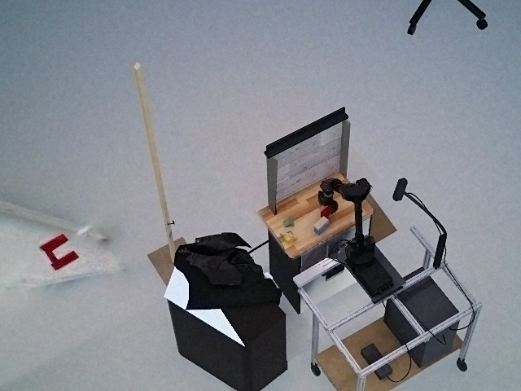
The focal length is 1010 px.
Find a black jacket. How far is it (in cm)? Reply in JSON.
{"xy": [216, 255], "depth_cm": 387.7}
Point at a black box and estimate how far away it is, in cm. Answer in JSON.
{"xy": [247, 344], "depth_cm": 371.8}
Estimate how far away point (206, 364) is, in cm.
411.6
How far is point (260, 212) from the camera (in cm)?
397.4
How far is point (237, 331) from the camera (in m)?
3.741
